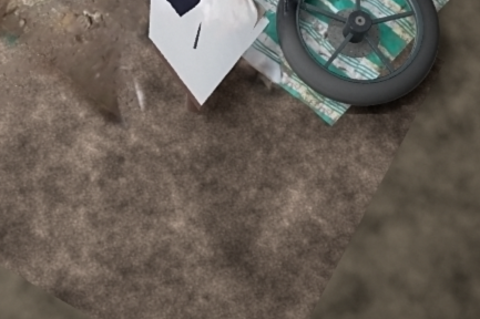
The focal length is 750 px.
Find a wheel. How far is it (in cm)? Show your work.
Pixel: (345, 27)
Endpoints: (276, 27), (440, 27)
Span in pixels = 440 − 276 = 164 px
Real span ≈ 53.7 cm
Depth = focal length × real span ÷ span in pixels = 750 × 53.7 ÷ 164 = 245.6 cm
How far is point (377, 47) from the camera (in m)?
2.443
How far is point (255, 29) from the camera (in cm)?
230.2
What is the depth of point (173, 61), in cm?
223.5
